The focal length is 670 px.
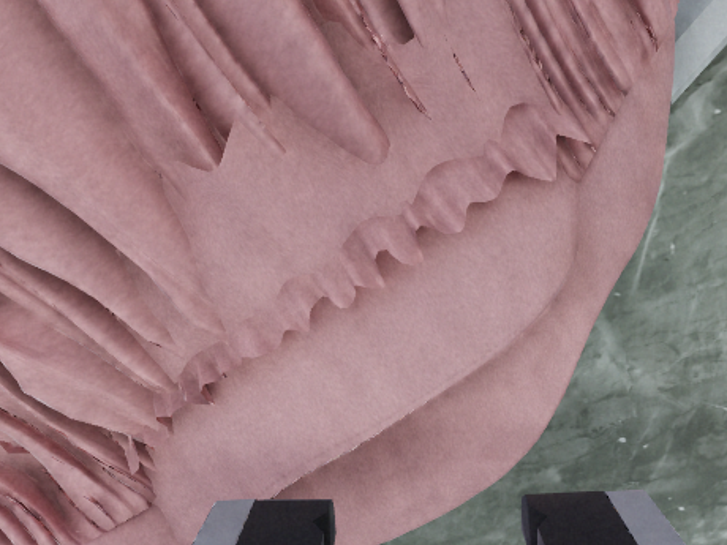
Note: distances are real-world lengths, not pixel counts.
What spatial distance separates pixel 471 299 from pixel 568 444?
0.180 meters

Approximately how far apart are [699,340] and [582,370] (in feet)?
0.169

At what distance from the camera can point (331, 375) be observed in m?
0.166

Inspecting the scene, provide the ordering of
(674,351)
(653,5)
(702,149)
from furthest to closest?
(674,351) > (702,149) > (653,5)

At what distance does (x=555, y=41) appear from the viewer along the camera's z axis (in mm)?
144

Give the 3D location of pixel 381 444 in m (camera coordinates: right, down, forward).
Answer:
(0.005, 0.048, 0.189)

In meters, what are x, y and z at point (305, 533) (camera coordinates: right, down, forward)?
(-0.006, 0.029, 0.076)

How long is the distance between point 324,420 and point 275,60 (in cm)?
8.5

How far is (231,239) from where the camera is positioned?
16.2 centimetres

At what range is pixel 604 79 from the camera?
0.145m

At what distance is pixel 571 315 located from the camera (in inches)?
7.05

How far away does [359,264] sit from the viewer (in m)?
0.160

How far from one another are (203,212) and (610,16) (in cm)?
10.2

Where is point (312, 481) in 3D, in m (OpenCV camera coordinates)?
(-0.014, 0.059, 0.192)

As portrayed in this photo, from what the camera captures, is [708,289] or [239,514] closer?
[239,514]

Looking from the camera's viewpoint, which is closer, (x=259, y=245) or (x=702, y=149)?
(x=259, y=245)

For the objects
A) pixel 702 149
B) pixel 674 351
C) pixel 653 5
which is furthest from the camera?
pixel 674 351

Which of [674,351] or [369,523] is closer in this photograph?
[369,523]

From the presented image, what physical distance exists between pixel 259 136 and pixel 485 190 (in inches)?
2.09

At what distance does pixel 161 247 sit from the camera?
0.162 m

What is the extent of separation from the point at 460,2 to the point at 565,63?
2.7cm

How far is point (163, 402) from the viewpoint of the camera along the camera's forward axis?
0.583ft

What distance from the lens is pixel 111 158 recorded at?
0.160 metres
